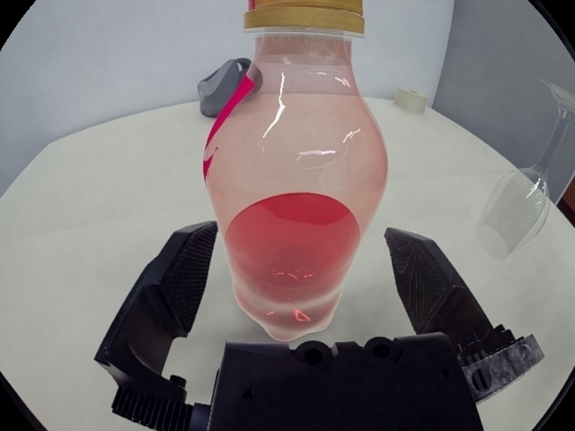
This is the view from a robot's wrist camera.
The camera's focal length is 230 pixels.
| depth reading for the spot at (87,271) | 13.8 cm |
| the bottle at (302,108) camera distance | 4.6 cm |
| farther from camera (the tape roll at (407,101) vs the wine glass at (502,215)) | The tape roll |
